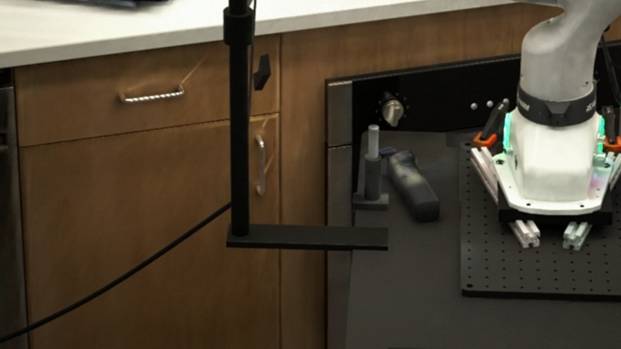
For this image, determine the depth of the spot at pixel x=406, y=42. around 4.68 m
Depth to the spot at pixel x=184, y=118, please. around 4.62 m
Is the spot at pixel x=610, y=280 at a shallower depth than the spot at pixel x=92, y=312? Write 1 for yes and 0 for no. 1
